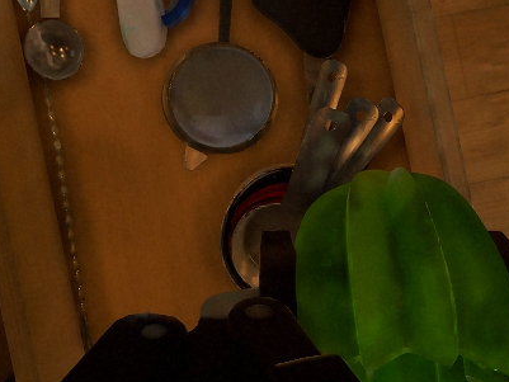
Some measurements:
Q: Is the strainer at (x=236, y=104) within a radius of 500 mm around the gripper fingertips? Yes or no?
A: yes
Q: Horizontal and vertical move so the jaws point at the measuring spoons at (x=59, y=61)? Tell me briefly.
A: About 161 mm to the left and 8 mm up.
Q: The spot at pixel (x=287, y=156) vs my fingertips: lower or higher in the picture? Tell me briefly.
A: The spot at pixel (x=287, y=156) is higher in the picture.
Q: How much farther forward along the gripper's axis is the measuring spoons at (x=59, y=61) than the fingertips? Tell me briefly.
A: The measuring spoons at (x=59, y=61) are 297 mm ahead.
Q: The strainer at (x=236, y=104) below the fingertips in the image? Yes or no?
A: No.
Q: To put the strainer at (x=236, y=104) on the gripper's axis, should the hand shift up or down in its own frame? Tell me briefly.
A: It's down.
